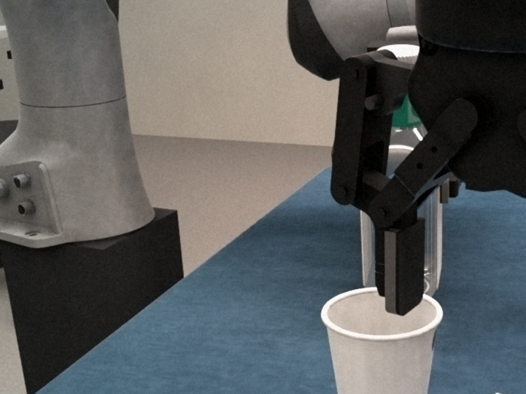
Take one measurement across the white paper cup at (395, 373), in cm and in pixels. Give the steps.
Actual size ≈ 6.1 cm
Opposite edges: (333, 365), (429, 378)
Size in pixels = √((429 - 333)² + (378 - 365)²) = 97 px
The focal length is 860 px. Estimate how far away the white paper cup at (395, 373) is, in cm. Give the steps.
Depth = focal length · actual size / size in pixels = 860 · 6.1 / 97 = 54.1 cm
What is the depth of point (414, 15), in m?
0.821
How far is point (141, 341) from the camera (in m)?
0.694
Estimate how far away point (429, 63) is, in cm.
30.7
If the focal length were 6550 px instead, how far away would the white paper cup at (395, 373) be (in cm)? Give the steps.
Depth = focal length · actual size / size in pixels = 6550 · 6.1 / 97 = 411.9 cm
